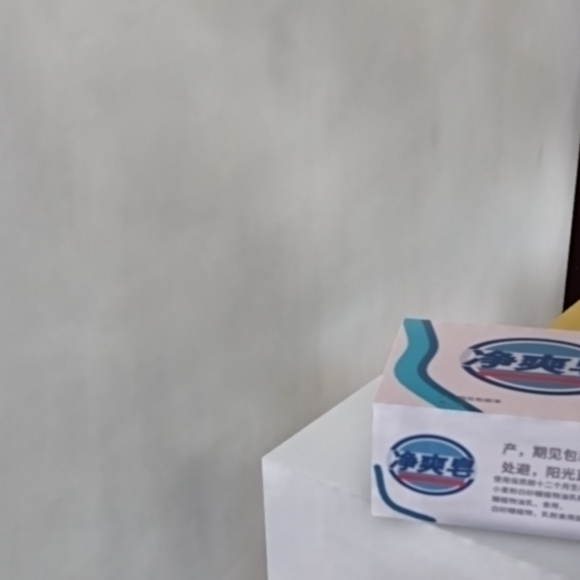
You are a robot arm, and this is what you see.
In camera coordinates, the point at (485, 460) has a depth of 24.4 cm.
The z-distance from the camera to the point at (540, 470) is 24.1 cm.
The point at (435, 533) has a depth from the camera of 25.6 cm.
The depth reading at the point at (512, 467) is 24.3 cm.
